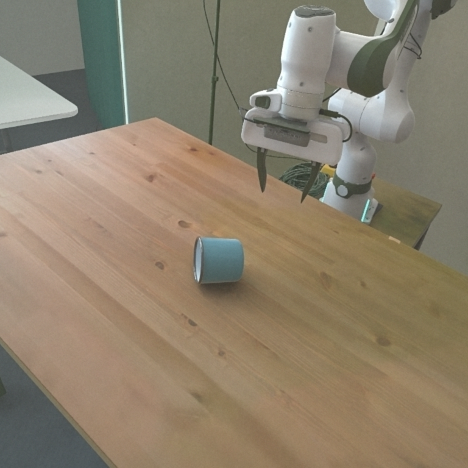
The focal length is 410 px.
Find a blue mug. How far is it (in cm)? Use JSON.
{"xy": [228, 256], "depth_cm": 72.8}
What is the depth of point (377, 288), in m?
0.833
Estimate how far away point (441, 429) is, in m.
0.601
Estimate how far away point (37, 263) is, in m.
0.743
